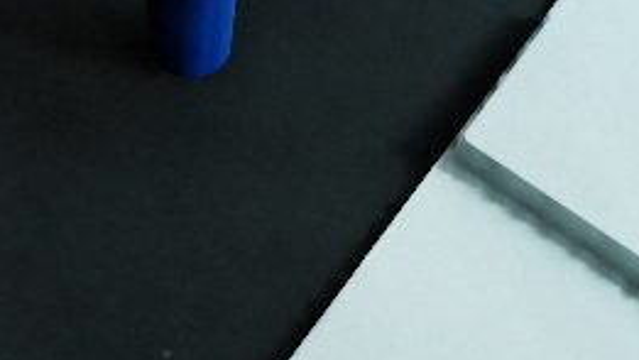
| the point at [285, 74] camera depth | 0.283 m |
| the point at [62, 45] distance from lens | 0.271 m |
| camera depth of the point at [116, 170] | 0.248 m |
